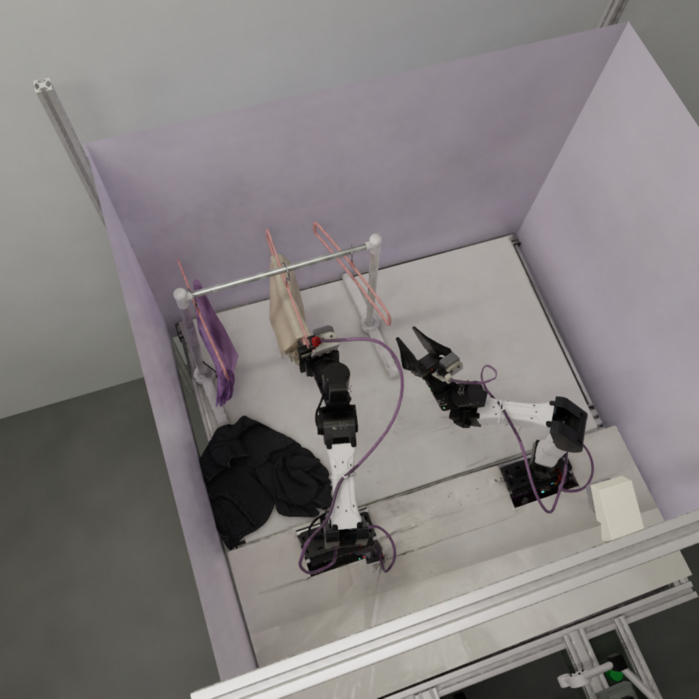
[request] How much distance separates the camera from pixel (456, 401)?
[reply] 1.6 metres
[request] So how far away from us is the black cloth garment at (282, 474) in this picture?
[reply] 1.9 metres
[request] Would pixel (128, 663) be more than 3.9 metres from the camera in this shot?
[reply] no
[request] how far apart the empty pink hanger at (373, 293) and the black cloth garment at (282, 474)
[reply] 0.6 metres
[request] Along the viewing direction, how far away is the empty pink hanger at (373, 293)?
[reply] 1.6 metres
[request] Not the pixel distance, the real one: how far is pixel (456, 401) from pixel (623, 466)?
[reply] 0.7 metres
